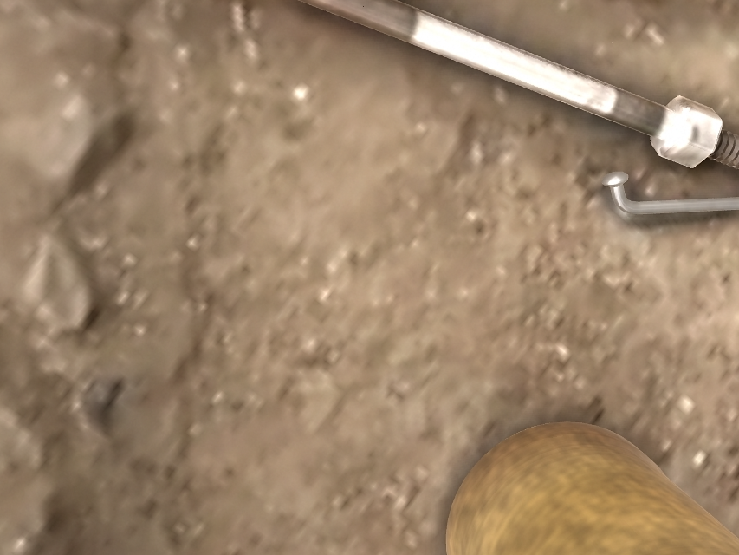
Depth reading at the thin axle bolt @ (x=690, y=130)? Measure in centimeters. A rough figure will do. Leave out the unit. 23
Report the point-to-point distance between the thin axle bolt @ (x=690, y=130) and the loose spoke @ (x=618, y=195). Measure in centimeters. A rough figure will do. Leave out the unit. 2
Give the depth of the loose spoke @ (x=618, y=195) relative to the camera. Measure in centimeters. A rough figure will do. Leave out the unit. 24
